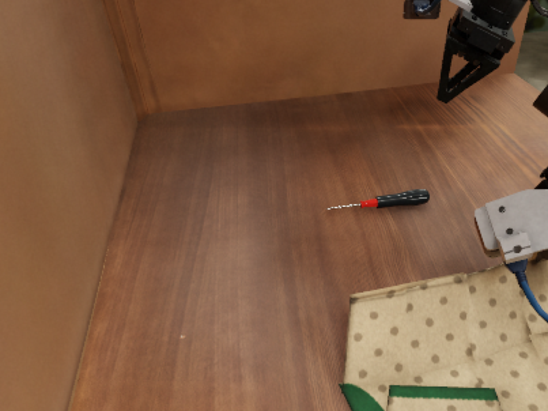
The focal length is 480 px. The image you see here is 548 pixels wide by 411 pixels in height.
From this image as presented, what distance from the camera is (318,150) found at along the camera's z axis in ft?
2.732

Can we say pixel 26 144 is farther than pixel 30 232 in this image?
Yes

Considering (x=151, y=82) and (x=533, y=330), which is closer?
(x=533, y=330)

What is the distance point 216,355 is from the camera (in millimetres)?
486

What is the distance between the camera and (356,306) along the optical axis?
1.419ft

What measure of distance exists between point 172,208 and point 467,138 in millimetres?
507

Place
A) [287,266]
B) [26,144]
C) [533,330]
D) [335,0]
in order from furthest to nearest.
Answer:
1. [335,0]
2. [287,266]
3. [26,144]
4. [533,330]

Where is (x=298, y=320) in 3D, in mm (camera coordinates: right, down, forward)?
(28, 128, 514)

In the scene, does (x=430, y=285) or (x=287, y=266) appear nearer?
(x=430, y=285)

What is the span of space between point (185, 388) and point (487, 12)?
1.679ft

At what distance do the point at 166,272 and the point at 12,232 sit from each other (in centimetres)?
20.8

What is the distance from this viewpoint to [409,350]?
0.431 m

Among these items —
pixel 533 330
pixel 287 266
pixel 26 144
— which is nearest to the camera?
pixel 533 330

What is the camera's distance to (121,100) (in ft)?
2.930

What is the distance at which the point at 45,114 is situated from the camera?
0.551 meters

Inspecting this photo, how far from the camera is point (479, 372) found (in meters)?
0.421

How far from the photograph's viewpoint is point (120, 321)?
0.543 m

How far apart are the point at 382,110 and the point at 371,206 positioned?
33.5 cm

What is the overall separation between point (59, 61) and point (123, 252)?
0.236 meters

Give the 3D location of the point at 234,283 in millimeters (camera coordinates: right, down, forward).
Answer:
(-46, 96, 575)

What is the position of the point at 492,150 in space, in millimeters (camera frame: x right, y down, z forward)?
(364, -89, 781)

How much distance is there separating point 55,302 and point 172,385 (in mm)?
136

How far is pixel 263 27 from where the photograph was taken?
95.1 cm
